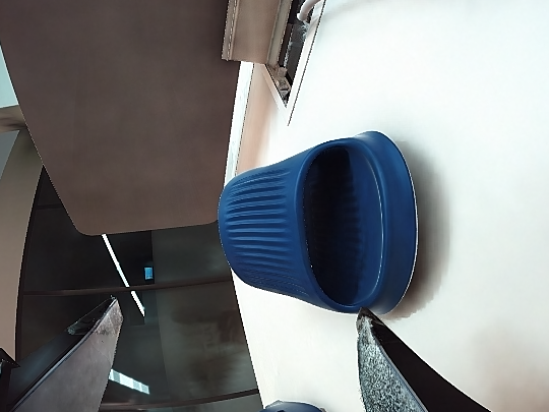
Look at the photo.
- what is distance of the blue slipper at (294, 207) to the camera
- 16.9 cm
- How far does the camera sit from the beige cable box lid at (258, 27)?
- 31.1 cm
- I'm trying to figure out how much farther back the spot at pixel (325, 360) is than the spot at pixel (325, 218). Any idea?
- 5.4 cm
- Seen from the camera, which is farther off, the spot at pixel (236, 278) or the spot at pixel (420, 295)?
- The spot at pixel (236, 278)
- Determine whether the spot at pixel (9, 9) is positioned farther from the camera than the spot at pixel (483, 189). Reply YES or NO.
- YES
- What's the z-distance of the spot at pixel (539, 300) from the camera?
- 8.2 cm
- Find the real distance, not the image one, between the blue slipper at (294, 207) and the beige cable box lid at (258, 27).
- 24.8 cm
